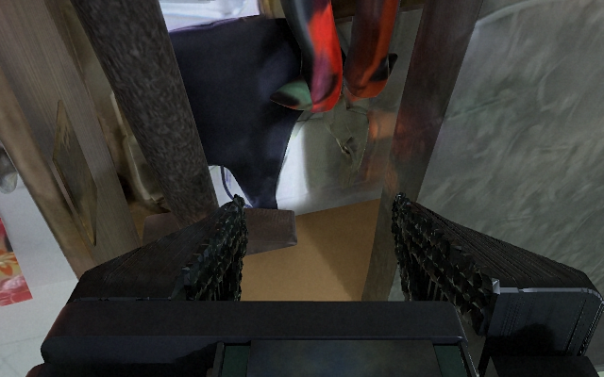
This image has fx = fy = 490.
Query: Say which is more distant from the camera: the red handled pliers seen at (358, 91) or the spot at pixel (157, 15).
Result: red handled pliers seen at (358, 91)
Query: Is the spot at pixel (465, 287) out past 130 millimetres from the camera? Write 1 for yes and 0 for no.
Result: 0
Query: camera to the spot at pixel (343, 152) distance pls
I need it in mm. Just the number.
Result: 318
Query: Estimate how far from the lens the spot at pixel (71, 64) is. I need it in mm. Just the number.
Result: 229
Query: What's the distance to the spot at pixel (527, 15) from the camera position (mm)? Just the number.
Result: 152
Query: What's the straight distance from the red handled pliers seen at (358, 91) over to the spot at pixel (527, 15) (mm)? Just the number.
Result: 124
